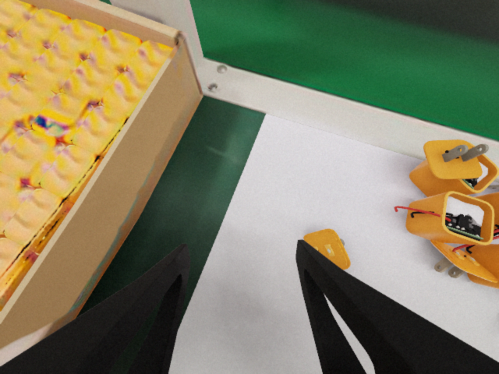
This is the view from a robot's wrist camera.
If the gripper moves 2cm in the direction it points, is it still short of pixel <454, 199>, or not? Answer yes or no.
yes
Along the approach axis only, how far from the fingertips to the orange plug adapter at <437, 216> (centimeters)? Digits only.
2.7
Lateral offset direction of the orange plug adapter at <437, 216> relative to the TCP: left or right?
right
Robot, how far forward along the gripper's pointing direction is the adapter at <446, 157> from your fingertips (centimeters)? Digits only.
4.8
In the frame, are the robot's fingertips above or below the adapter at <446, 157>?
below
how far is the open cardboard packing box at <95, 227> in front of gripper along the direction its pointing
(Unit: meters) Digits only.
0.022
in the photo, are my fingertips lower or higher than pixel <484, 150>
lower
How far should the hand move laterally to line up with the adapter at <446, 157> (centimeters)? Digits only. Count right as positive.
14.6
